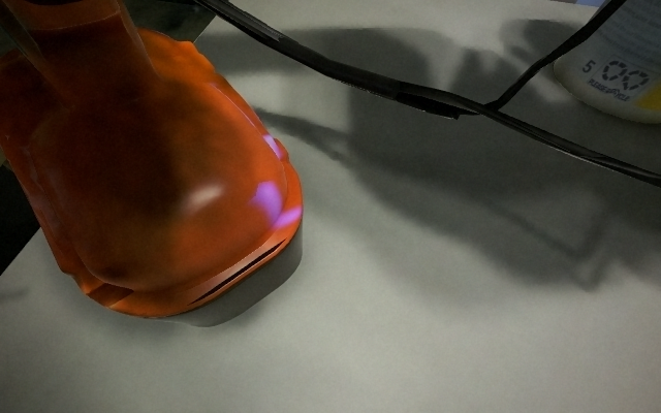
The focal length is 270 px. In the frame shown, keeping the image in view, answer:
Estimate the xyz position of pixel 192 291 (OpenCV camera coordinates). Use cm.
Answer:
(-4.4, 2.7, 8.5)

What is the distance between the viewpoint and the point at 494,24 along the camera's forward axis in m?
0.309

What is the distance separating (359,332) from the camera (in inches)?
4.84

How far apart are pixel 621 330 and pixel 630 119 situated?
19.6 cm

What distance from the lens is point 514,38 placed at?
0.293 meters

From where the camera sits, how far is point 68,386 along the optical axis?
0.346 ft

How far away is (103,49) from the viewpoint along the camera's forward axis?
7.3 cm

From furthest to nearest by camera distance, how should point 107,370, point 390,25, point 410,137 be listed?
1. point 390,25
2. point 410,137
3. point 107,370

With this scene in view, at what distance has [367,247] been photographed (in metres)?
0.146

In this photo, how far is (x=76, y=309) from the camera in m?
0.120

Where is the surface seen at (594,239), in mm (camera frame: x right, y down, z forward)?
(157, 19, 159)

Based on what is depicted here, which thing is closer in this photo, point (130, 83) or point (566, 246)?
point (130, 83)

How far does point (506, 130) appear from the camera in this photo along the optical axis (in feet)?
0.682

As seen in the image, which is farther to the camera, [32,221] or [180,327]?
[32,221]

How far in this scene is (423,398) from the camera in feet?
0.365

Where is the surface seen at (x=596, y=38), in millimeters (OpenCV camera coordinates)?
(216, -136, 218)

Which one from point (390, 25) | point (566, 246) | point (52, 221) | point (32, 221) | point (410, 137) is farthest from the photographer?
point (32, 221)

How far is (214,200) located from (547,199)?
198 millimetres

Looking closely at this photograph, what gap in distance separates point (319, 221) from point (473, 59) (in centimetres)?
23.8

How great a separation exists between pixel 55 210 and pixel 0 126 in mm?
36

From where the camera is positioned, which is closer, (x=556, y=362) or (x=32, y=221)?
(x=556, y=362)

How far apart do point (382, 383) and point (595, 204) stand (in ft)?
0.584

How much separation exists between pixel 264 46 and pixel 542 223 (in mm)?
262
